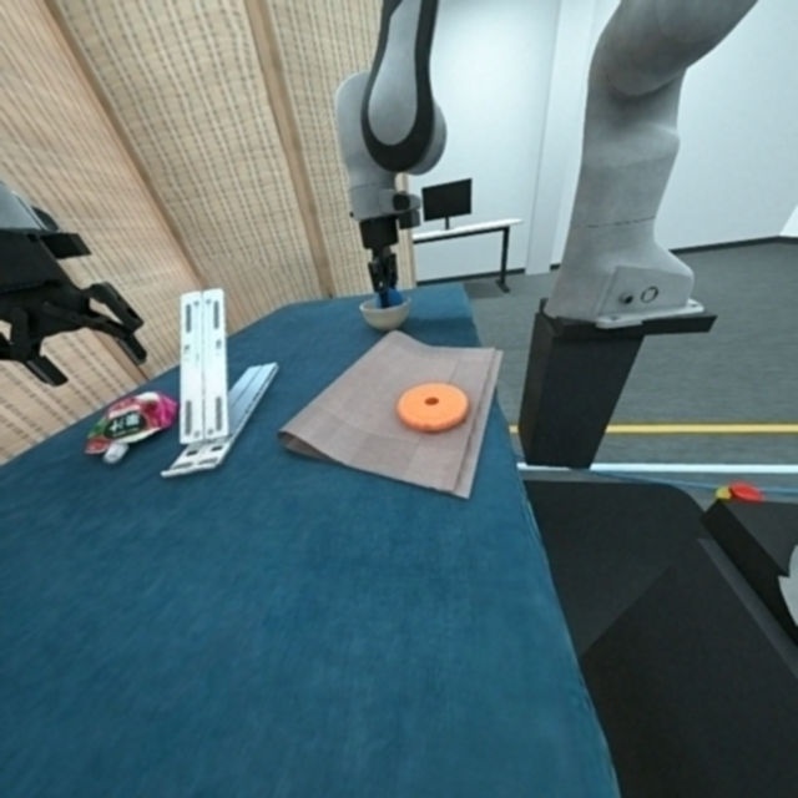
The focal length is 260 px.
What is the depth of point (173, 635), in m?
0.171
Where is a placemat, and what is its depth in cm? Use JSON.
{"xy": [390, 447], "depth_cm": 28.1}
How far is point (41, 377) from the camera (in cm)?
32.8
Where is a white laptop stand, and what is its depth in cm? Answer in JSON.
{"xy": [207, 437], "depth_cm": 32.6}
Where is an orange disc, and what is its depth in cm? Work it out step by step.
Pixel: (413, 405)
Endpoints: (398, 407), (467, 407)
Span in the image = 467 - 398 = 69 px
Real span ≈ 8.3 cm
Distance = focal length · real span / span in the image = 260 · 8.3 / 69 = 31.3 cm
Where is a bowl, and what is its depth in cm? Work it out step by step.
Pixel: (380, 318)
Endpoints: (364, 315), (408, 311)
Span in the image = √((408 - 364)² + (315 - 311)²) = 44 px
Real span ≈ 10.1 cm
Distance = focal length · real span / span in the image = 260 · 10.1 / 44 = 59.7 cm
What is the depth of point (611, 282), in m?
0.399
